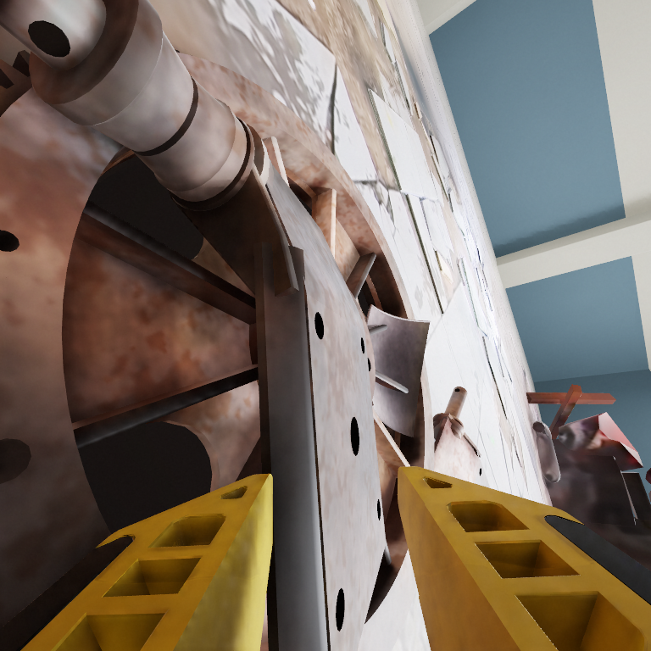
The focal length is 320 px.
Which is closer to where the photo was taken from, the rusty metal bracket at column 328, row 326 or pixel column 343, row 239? the rusty metal bracket at column 328, row 326
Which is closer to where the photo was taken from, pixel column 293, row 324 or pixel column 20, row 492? pixel column 20, row 492
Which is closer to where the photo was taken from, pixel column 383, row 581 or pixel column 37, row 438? pixel column 37, row 438
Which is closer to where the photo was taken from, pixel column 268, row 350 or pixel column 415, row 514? pixel column 415, row 514
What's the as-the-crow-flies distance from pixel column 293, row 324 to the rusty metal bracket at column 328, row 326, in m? about 0.03m
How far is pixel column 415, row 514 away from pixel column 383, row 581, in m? about 0.14m
